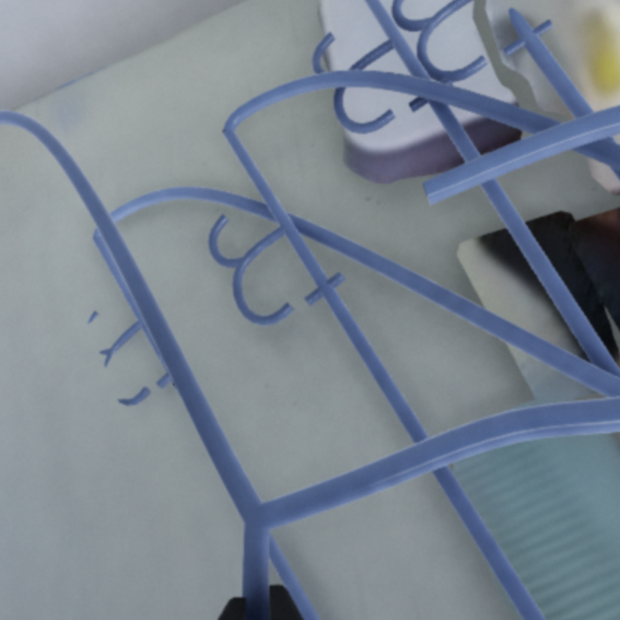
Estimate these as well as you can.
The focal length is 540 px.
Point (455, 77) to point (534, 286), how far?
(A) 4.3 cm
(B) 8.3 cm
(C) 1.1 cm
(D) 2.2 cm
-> B
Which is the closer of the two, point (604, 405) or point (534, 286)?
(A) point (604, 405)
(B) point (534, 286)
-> A
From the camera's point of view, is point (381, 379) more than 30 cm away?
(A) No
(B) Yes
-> A
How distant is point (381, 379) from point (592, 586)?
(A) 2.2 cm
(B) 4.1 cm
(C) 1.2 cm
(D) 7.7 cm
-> D
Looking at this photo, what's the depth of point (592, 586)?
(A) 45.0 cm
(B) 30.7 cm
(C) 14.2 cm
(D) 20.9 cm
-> C
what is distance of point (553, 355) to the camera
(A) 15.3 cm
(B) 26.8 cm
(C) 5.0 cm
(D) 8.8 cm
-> A
